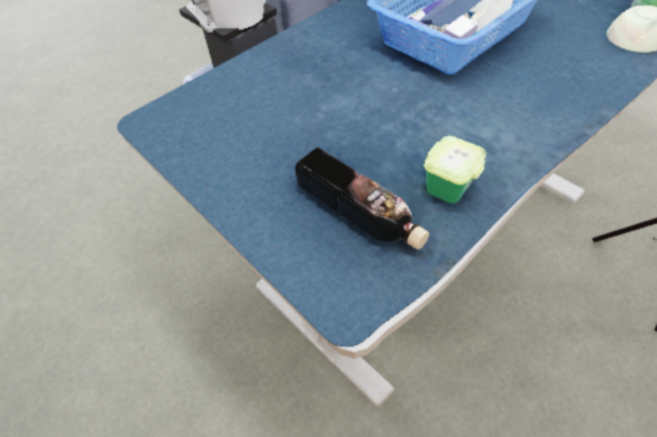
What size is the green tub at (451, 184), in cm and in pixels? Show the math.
Physical size: about 10.0 cm
Opposite edges: (440, 197), (464, 141)
Size in the image = sqrt((464 - 440)^2 + (197 - 141)^2) = 61 px
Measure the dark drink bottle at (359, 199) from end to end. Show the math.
Physical size: about 22.4 cm
Opposite edges: (300, 160), (409, 233)
Size in the image = sqrt((409 - 300)^2 + (233 - 160)^2) = 131 px
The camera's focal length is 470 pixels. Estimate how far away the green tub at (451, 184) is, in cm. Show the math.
Depth = focal length * physical size / size in the image = 470 * 10.0 / 61 = 77.0 cm
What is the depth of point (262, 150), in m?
0.91
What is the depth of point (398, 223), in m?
0.71
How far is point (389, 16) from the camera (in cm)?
97.3
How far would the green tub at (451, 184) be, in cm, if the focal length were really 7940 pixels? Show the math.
Depth = focal length * physical size / size in the image = 7940 * 10.0 / 61 = 1301.6 cm
